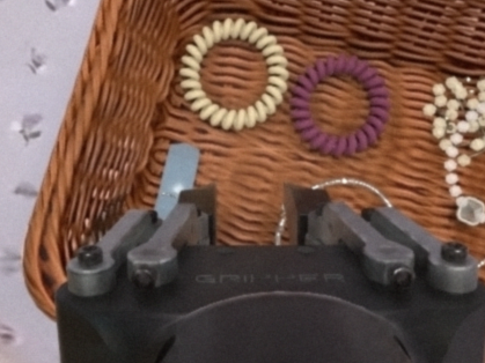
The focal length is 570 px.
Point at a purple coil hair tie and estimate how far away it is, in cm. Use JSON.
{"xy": [317, 138], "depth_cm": 27.4}
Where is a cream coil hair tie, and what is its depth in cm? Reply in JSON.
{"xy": [271, 109], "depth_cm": 27.9}
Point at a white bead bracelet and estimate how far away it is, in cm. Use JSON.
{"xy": [465, 208], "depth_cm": 26.7}
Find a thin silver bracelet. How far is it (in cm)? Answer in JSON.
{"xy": [346, 180], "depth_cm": 27.9}
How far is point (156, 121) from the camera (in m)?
0.280
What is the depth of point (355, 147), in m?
0.279
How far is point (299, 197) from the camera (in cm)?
19.2
